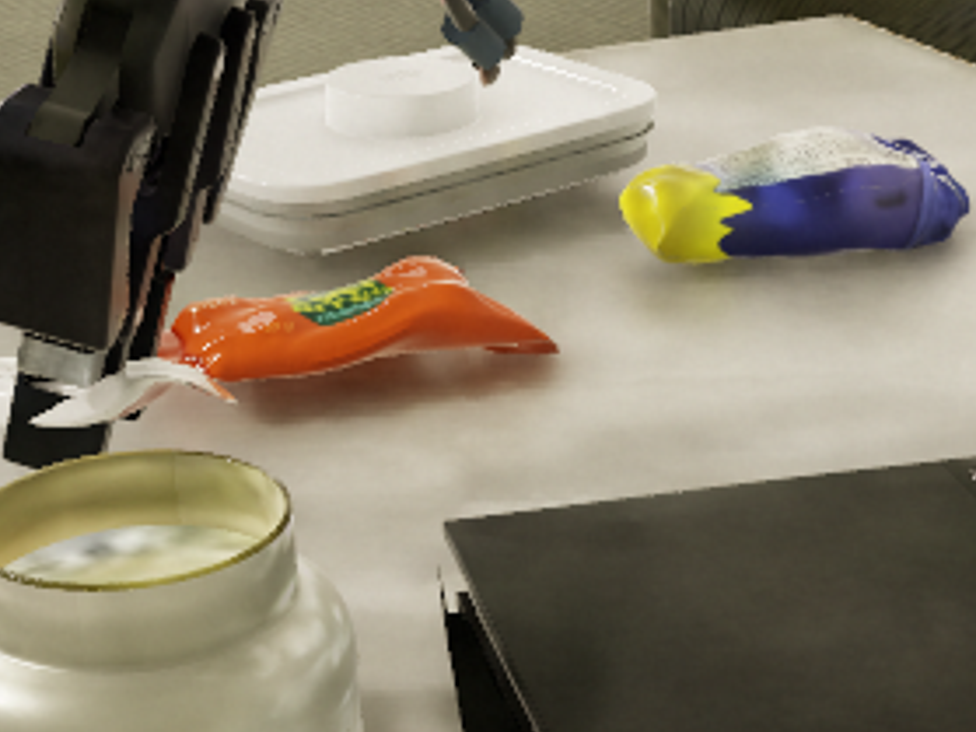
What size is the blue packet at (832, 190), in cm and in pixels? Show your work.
Real size ≈ 11.2 cm
Edge pixels: (619, 206), (957, 182)
Apparent size = √((957 − 619)² + (206 − 182)²) = 339 px
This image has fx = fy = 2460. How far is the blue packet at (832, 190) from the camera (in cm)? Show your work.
Distance = focal length × real size ÷ apparent size = 2460 × 11.2 ÷ 339 = 81.3 cm
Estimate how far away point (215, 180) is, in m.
0.560
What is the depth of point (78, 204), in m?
0.482
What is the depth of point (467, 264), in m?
0.776
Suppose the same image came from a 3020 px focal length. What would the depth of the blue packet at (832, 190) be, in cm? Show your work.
Distance = focal length × real size ÷ apparent size = 3020 × 11.2 ÷ 339 = 99.8 cm
